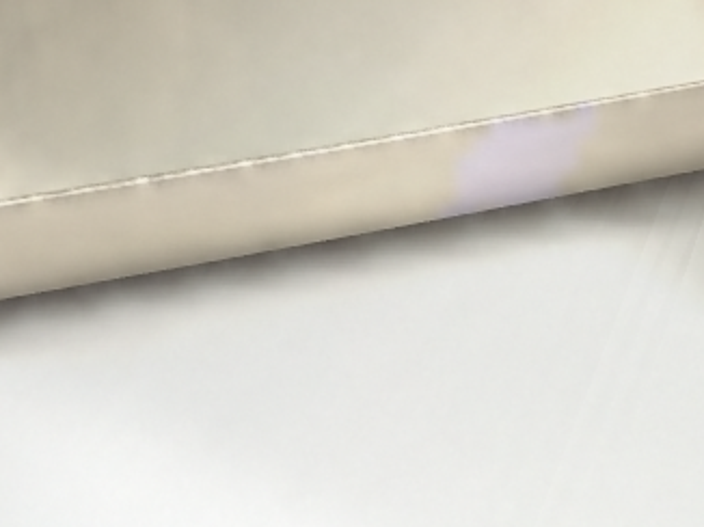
I want to know how far point (x=543, y=441) is from the camera. Spell it out.
Answer: Eighteen centimetres
Point (x=551, y=331) and point (x=52, y=232): which one is nearer to the camera?
Answer: Point (x=52, y=232)
I need to know which of point (x=499, y=264) and point (x=366, y=78) is farther from the camera.
Answer: Point (x=499, y=264)
Let me know the depth of point (x=78, y=327). Spell it out.
Answer: Eighteen centimetres
Tell me how far it is between point (x=499, y=264) and point (x=543, y=441). Spell it out.
Answer: Two centimetres
Depth to point (x=72, y=320), please. Spell it out.
Answer: Eighteen centimetres
